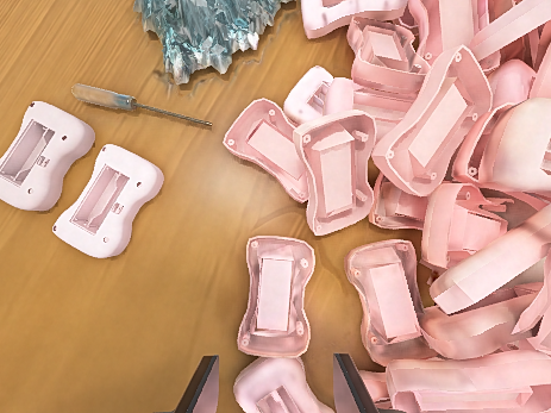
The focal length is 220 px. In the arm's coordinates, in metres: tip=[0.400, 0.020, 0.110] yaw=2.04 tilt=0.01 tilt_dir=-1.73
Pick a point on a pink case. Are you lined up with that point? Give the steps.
Pink case: pixel (336, 152)
Spot straight below the gripper: (277, 313)
Gap right in the image: about 0.038 m
Gap up in the image: about 0.113 m
Image right, in the arm's axes = (cos(yaw), sin(yaw)) = (cos(2.04), sin(2.04)) = (-0.452, 0.892)
Image up, in the arm's axes = (-sin(yaw), cos(yaw)) = (-0.892, -0.452)
Move = gap right * image right + gap up * image up = 0.038 * (-0.452, 0.892) + 0.113 * (-0.892, -0.452) = (-0.118, -0.017) m
New position = tip + move = (0.400, 0.020) + (-0.118, -0.017) = (0.282, 0.003) m
Distance to move = sqrt((-0.118)^2 + (-0.017)^2) = 0.119 m
Lined up (within 0.02 m)? 0.119 >= 0.02, so no
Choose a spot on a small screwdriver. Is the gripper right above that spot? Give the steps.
Small screwdriver: pixel (88, 95)
Spot straight below the gripper: (277, 313)
Gap right in the image: about -0.157 m
Gap up in the image: about 0.173 m
Image right, in the arm's axes = (cos(yaw), sin(yaw)) = (cos(2.04), sin(2.04)) = (-0.452, 0.892)
Image up, in the arm's axes = (-sin(yaw), cos(yaw)) = (-0.892, -0.452)
Move = gap right * image right + gap up * image up = -0.157 * (-0.452, 0.892) + 0.173 * (-0.892, -0.452) = (-0.083, -0.218) m
New position = tip + move = (0.400, 0.020) + (-0.083, -0.218) = (0.317, -0.198) m
Distance to move = sqrt((-0.083)^2 + (-0.218)^2) = 0.233 m
Lined up (within 0.02 m)? 0.233 >= 0.02, so no
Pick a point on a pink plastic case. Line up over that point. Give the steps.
Pink plastic case: pixel (105, 237)
Spot straight below the gripper: (277, 313)
Gap right in the image: about -0.131 m
Gap up in the image: about 0.056 m
Image right, in the arm's axes = (cos(yaw), sin(yaw)) = (cos(2.04), sin(2.04)) = (-0.452, 0.892)
Image up, in the arm's axes = (-sin(yaw), cos(yaw)) = (-0.892, -0.452)
Move = gap right * image right + gap up * image up = -0.131 * (-0.452, 0.892) + 0.056 * (-0.892, -0.452) = (0.009, -0.142) m
New position = tip + move = (0.400, 0.020) + (0.009, -0.142) = (0.409, -0.122) m
Distance to move = sqrt(0.009^2 + (-0.142)^2) = 0.142 m
Already lined up (within 0.02 m)? 0.142 >= 0.02, so no
